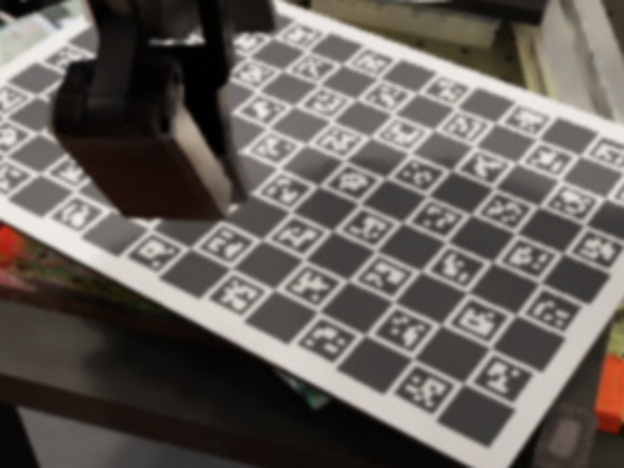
How far off is the spot at [377, 375] from whoever took this picture?
a: 114 millimetres
b: 407 millimetres
c: 61 millimetres
d: 216 millimetres
-> b
Which is nearer to us in this shot, the spot at [370, 69] or the spot at [111, 102]?
a: the spot at [370, 69]
b: the spot at [111, 102]
-> b
Give me the depth of the spot at [309, 325].
a: 814 millimetres
b: 115 millimetres
c: 221 millimetres
d: 424 millimetres
-> d
Roughly how much farther back than the spot at [130, 172] is the spot at [618, 337]?
a: 196 millimetres
b: 482 millimetres
c: 307 millimetres
-> a
What's the camera depth reading for the spot at [102, 266]?
a: 746 millimetres
b: 158 millimetres
c: 445 millimetres
d: 266 millimetres
-> c
